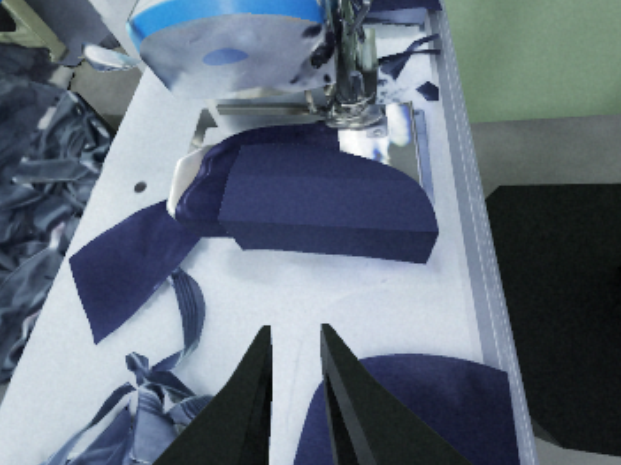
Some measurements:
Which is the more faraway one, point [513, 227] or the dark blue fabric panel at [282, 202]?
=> Point [513, 227]
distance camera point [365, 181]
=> 22.7 cm
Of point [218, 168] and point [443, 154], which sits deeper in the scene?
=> Point [443, 154]
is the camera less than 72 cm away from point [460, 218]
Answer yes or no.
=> Yes
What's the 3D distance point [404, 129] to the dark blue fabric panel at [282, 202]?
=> 12.0 cm
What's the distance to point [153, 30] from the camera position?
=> 15.3 cm
